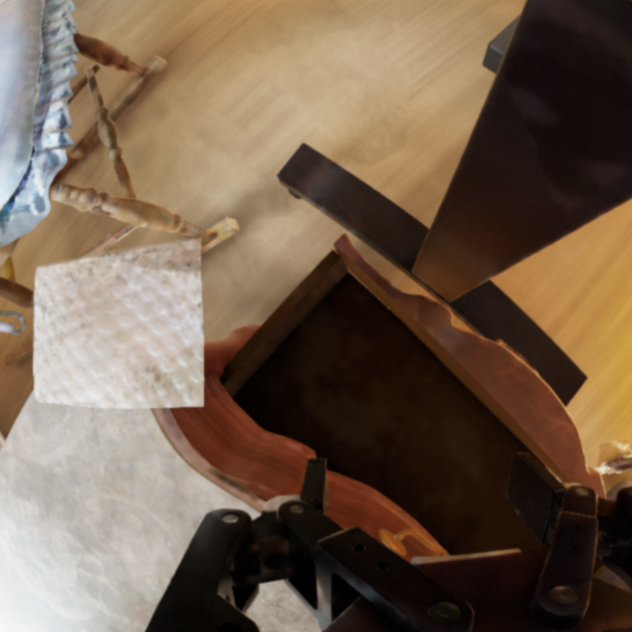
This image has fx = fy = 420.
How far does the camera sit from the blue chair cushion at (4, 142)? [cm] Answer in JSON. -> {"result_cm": 34.2}
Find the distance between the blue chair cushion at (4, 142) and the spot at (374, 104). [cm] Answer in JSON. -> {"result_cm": 65.1}
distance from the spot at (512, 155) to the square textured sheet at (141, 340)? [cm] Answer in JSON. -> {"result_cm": 20.7}
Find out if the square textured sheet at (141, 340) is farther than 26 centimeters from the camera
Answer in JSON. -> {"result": false}
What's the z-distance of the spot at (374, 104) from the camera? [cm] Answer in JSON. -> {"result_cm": 75.6}
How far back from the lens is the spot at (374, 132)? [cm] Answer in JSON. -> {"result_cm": 75.2}
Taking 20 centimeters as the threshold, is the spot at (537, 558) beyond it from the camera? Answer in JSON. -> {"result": false}
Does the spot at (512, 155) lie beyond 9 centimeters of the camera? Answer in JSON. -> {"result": true}
